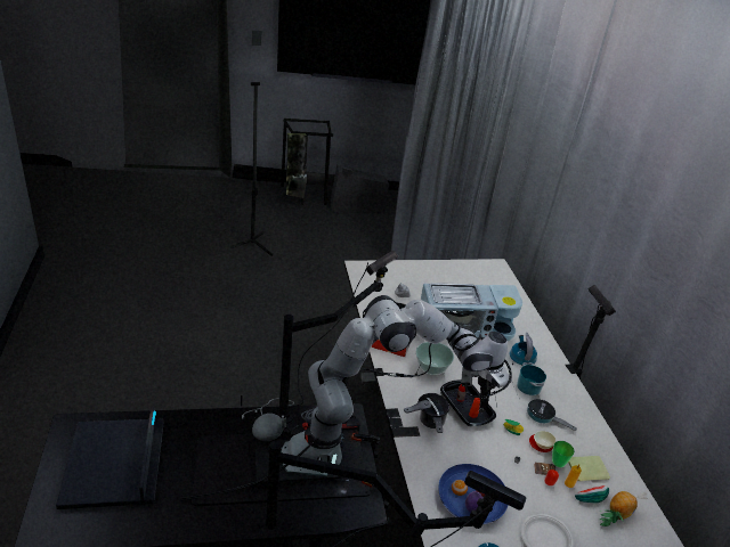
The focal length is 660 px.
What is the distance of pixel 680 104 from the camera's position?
264.7cm

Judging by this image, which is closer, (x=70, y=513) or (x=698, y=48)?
(x=70, y=513)

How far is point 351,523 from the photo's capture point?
2.282m

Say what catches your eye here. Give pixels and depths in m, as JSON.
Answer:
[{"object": "orange pineapple", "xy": [619, 504], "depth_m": 2.336}, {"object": "dark grey panel", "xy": [120, 447], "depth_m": 2.408}, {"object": "teal pot", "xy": [528, 377], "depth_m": 2.918}, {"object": "green cup", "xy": [565, 454], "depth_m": 2.552}]

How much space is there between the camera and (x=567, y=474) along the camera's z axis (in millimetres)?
2506

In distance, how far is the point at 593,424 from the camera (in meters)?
2.737

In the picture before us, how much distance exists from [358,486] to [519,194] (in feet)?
6.934

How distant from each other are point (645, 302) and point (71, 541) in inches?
93.82

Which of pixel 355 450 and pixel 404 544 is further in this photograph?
pixel 404 544

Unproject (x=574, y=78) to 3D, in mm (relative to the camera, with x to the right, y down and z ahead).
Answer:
(1043, -975, 3312)

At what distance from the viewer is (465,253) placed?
436.9cm

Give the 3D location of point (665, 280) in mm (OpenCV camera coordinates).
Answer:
(1244, 31, 2750)

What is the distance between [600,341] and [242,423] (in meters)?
1.752

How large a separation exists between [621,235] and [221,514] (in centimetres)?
207.3

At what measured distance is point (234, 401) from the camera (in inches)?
144.86

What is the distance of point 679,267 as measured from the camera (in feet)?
8.784

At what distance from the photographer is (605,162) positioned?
312.5 cm

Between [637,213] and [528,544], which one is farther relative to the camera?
[637,213]
